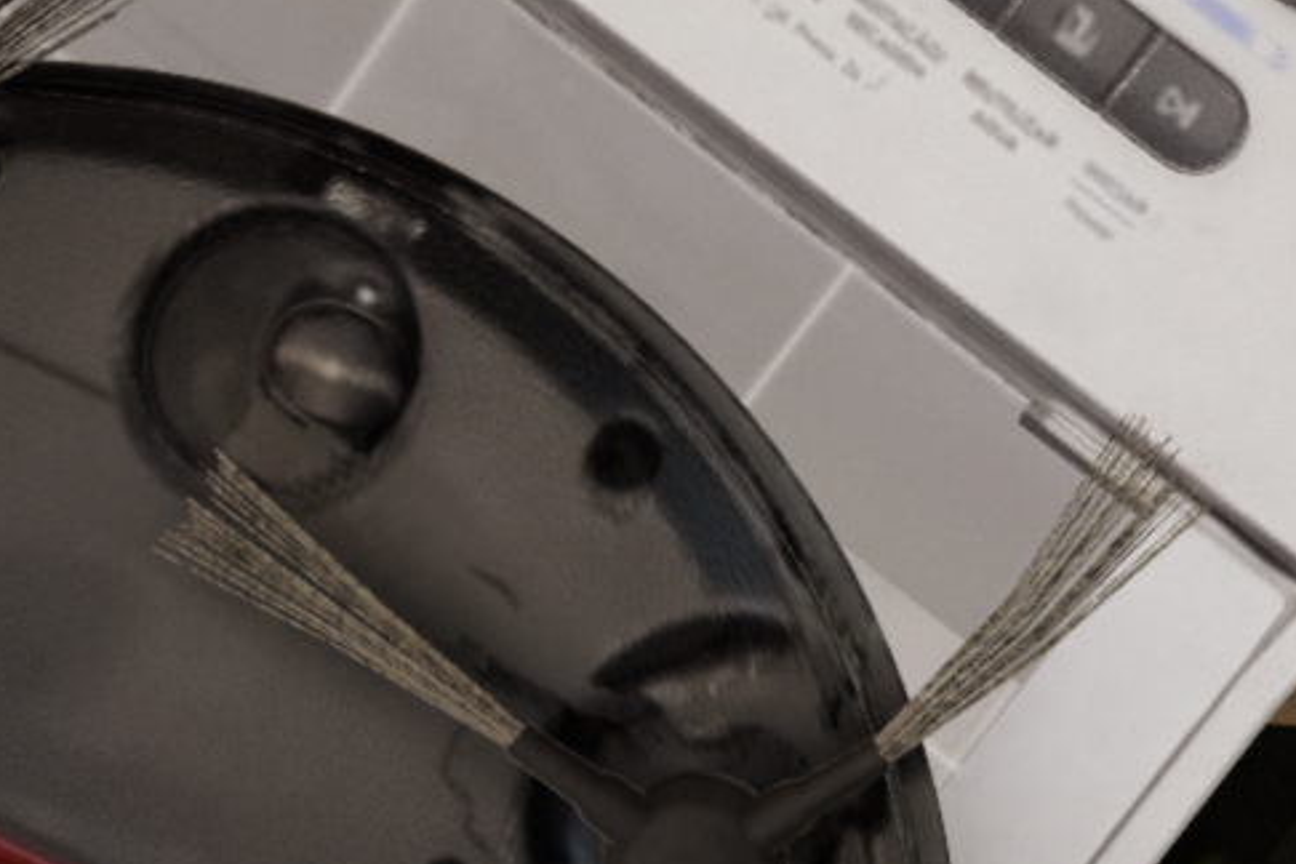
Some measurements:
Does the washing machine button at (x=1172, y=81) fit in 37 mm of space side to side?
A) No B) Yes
B) Yes
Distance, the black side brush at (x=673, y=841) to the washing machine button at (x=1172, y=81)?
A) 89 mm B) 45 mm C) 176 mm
C) 176 mm
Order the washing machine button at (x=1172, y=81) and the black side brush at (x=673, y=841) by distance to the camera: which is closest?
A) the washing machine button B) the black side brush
B) the black side brush
